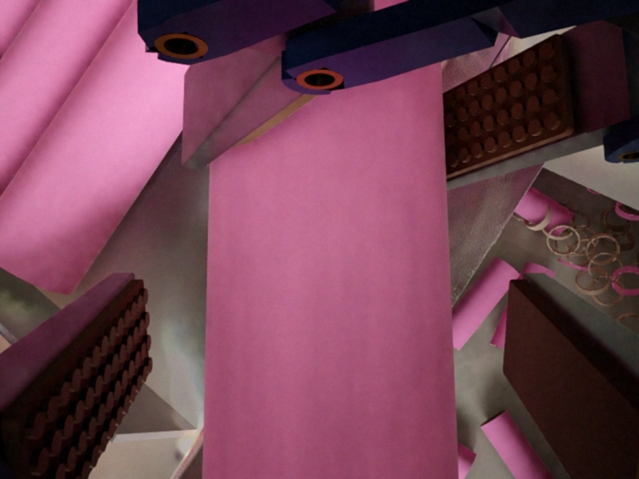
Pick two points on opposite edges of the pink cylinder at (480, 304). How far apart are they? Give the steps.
Real size: about 5.2 cm
Edges: (465, 293), (489, 312)
Size in the image = sqrt((489 - 465)^2 + (312 - 293)^2) = 31 px
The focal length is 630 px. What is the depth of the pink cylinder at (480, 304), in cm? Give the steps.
Distance from the camera = focal length * real size / size in the image = 630 * 5.2 / 31 = 105.7 cm
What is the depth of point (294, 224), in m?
0.115
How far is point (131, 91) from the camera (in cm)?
29.0
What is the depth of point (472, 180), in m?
0.148
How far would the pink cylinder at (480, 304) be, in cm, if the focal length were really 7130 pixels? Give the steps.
Distance from the camera = focal length * real size / size in the image = 7130 * 5.2 / 31 = 1196.0 cm
